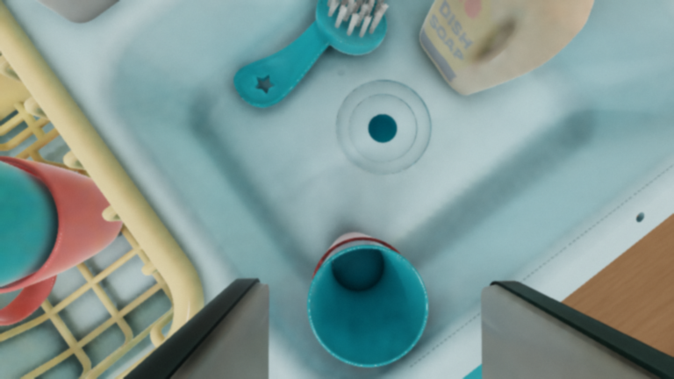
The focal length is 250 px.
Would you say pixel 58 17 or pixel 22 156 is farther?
pixel 22 156

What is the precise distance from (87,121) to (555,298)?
0.629 ft

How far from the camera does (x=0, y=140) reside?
6.24 inches

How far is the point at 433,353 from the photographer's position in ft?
0.311

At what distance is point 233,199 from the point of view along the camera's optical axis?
0.457 ft

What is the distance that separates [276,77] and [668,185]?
18.5cm

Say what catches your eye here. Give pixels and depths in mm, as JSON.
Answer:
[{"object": "yellow dish rack", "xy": [20, 85], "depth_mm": 128}, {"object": "teal cup", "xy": [359, 298], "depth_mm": 129}, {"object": "teal scrub brush", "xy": [354, 22], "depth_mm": 132}]

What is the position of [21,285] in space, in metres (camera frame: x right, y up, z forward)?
(-0.133, -0.040, 0.107)

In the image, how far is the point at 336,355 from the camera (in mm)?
86

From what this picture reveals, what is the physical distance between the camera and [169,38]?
113 mm

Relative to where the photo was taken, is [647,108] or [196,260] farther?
[647,108]

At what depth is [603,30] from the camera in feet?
0.405

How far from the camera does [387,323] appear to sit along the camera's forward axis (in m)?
0.104

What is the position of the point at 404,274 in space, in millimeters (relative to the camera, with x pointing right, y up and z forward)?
(28, -35, 104)

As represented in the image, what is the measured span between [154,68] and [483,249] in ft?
0.589

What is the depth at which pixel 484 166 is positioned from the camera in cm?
15.6

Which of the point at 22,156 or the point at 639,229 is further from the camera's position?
the point at 22,156

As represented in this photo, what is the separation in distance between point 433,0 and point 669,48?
0.371 feet
